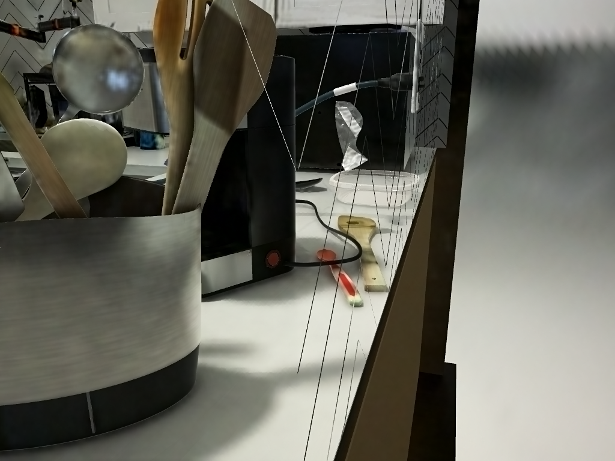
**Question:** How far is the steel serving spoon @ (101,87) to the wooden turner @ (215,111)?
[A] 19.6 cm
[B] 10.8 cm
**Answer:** B

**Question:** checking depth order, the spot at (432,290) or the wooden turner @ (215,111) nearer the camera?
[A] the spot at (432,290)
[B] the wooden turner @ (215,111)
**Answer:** B

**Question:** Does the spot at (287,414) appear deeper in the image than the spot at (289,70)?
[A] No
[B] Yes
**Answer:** A

